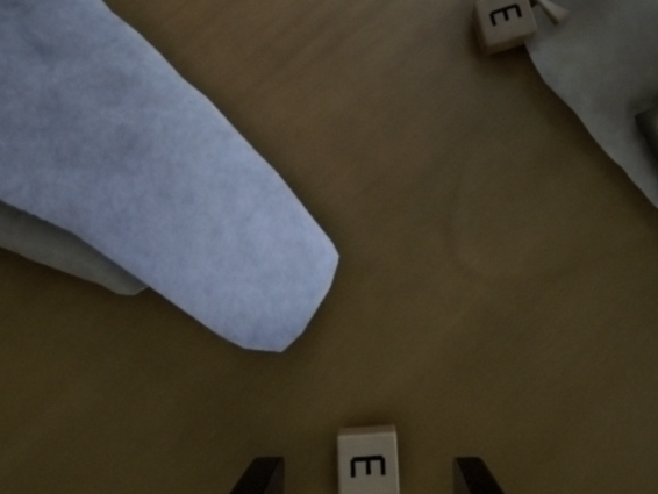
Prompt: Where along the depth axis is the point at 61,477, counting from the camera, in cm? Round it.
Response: 11

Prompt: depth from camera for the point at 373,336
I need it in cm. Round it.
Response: 10

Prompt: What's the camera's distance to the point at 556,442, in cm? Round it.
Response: 8

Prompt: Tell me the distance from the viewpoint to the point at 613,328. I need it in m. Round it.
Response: 0.09

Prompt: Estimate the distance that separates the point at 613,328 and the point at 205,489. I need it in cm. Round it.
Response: 15

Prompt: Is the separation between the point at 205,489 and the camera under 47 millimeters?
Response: no

